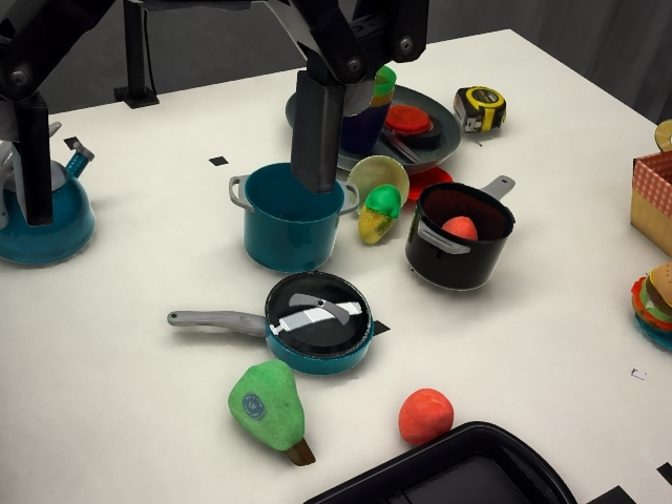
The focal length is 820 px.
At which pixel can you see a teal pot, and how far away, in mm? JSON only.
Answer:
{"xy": [276, 200], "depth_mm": 1001}

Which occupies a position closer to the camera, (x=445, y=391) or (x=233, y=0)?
(x=233, y=0)

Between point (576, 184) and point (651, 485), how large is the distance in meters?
0.504

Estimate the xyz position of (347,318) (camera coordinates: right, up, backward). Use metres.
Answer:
(0.011, -0.069, -0.854)

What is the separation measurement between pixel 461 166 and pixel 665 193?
0.909 ft

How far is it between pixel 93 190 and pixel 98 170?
0.042 m

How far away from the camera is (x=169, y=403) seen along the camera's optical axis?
78.4 cm

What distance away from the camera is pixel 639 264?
105.2cm

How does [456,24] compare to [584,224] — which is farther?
[456,24]

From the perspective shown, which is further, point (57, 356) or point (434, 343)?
point (434, 343)

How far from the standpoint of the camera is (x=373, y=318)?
35.81 inches

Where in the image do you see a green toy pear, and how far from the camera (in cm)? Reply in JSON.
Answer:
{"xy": [252, 407], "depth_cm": 73.9}

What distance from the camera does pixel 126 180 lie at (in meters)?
1.037

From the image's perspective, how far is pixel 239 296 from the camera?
907 millimetres

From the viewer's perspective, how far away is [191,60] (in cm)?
170.0

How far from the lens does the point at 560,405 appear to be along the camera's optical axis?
33.46 inches

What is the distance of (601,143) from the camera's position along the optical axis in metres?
1.273

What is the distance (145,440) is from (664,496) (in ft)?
1.607

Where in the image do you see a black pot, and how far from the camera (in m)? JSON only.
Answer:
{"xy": [450, 272], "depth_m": 0.924}

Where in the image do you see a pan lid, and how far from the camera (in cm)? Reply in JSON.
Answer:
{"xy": [300, 309], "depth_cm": 85.3}

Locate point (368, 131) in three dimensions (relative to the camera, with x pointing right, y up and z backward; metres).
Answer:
(0.043, 0.160, -1.097)
